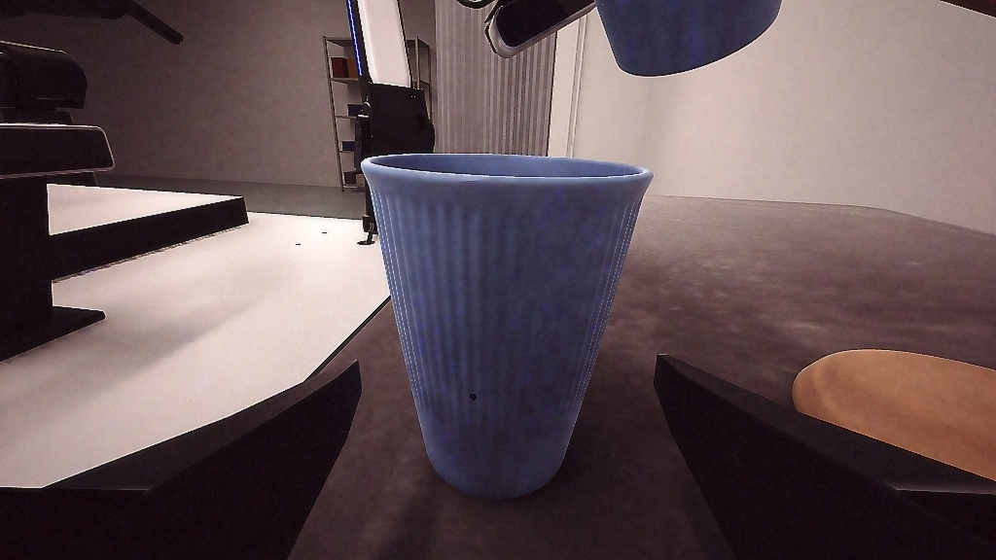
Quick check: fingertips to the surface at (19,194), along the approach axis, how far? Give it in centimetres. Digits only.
9.3

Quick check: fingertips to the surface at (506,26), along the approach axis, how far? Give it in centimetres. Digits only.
14.8

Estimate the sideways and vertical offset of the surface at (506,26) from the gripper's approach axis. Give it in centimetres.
right 0.1, up 12.9

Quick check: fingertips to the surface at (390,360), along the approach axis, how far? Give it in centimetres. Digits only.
8.4

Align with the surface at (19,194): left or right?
left

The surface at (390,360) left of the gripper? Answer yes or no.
yes

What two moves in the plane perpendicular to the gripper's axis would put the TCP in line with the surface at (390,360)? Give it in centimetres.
left 6.1, down 4.4

